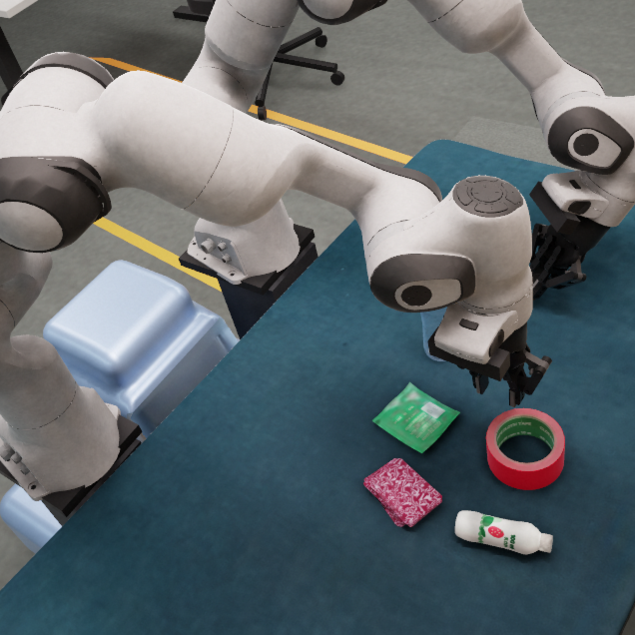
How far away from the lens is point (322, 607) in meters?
1.00

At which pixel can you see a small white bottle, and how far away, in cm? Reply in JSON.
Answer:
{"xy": [492, 526], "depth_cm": 99.8}

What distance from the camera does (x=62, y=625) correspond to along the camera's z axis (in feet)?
3.44

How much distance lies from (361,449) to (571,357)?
1.133 ft

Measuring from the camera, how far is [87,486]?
1.18m

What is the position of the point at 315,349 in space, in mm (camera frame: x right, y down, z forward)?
(-4, 53, 1302)

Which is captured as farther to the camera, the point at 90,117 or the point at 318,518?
the point at 318,518

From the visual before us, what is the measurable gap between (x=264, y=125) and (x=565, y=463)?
629 mm

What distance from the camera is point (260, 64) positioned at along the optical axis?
1134 millimetres

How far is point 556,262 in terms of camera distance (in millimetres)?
1211

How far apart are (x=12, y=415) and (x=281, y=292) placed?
543 millimetres

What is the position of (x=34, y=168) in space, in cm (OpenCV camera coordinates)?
(-24.7, -13.0, 67.8)

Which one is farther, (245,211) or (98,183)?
(245,211)

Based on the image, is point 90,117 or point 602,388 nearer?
point 90,117

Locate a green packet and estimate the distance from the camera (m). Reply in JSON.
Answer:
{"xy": [403, 415], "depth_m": 1.170}

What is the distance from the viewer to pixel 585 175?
3.727 ft

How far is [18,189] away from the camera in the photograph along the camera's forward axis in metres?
0.67

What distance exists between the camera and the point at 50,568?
1.11m

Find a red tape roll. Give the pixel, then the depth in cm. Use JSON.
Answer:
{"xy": [525, 474], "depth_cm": 103.5}

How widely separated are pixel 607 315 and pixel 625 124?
12.42 inches
